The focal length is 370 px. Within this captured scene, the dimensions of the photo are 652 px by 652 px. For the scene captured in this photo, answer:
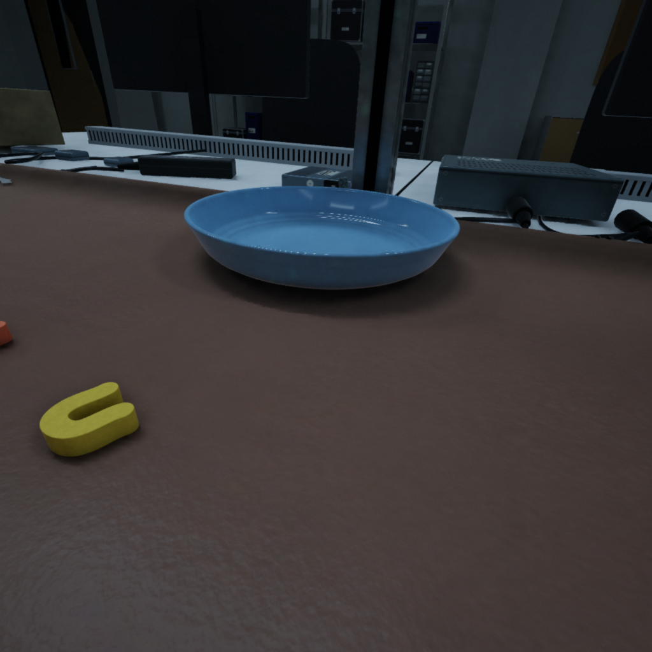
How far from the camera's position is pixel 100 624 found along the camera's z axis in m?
0.079

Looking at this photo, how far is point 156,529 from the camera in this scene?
3.83 inches

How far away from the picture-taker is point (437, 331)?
0.194m

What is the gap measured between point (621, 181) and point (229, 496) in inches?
21.43

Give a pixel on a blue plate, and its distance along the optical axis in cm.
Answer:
[287, 230], 33.0 cm

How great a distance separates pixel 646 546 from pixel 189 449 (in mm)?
135

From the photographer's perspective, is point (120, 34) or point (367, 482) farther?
point (120, 34)

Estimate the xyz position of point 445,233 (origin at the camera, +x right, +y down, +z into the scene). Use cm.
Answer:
(8.9, -6.9, 27.6)

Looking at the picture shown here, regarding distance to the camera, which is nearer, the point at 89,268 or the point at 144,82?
the point at 89,268

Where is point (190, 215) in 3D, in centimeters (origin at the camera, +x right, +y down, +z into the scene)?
(-9.4, -7.7, 25.6)

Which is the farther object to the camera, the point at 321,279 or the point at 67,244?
the point at 67,244

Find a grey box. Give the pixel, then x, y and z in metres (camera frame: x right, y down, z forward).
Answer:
(560, 186), at (0.289, -0.172, 0.453)

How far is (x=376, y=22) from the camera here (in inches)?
12.58

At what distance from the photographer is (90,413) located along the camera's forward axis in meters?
0.126

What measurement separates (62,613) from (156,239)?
27.0 cm

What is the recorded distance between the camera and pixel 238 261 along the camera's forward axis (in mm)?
215

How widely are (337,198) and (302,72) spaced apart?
2.322ft

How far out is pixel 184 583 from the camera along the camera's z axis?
8.7 centimetres

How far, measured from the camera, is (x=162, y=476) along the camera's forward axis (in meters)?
0.111
